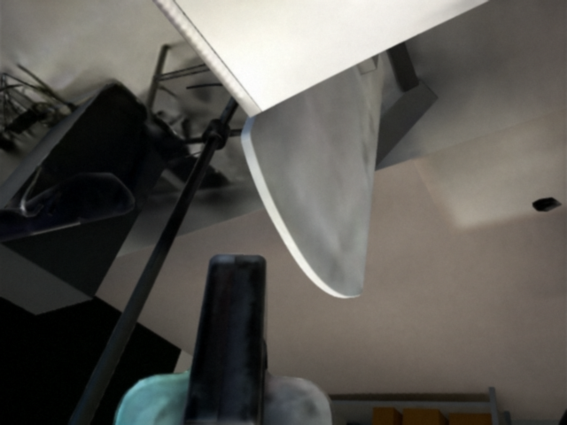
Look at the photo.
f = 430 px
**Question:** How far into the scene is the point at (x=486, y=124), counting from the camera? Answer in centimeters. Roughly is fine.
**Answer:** ~121cm

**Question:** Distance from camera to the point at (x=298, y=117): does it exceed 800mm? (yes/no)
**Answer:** No

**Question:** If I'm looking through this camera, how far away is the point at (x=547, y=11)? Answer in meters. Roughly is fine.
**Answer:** ~0.96m

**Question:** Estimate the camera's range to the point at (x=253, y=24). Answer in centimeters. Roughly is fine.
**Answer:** ~27cm

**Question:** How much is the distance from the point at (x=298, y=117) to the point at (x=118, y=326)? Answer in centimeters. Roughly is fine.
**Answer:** ~46cm

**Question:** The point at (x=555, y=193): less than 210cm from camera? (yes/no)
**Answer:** Yes

